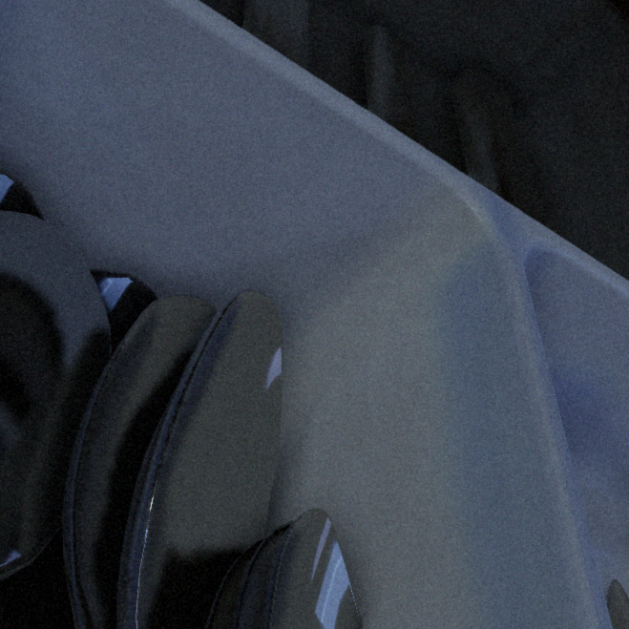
(1) Is the utensil at pixel (308, 619) less than 0.05 metres away from where the picture was taken? Return a boolean.
Solution: false
(2) what depth is pixel (295, 204) at
Round it. Tell me briefly.
Solution: Seen from the camera, pixel (295, 204) lies at a depth of 0.15 metres.
(3) Has pixel (282, 579) got more than 0.08 metres of space between it and the camera? Return a boolean.
Solution: true
(4) Which has the lower depth value, pixel (522, 550) or pixel (581, 39)? Tell me briefly.
Solution: From the camera's viewpoint, the closer of pixel (522, 550) and pixel (581, 39) is pixel (522, 550).
(5) Quick sanity check: pixel (345, 423) more than 0.3 metres out from the camera? Return a boolean.
Solution: false
(6) Depth estimate for pixel (24, 270), please. Round it. Tell me briefly.
Solution: Looking through the camera, pixel (24, 270) is about 0.12 metres away.
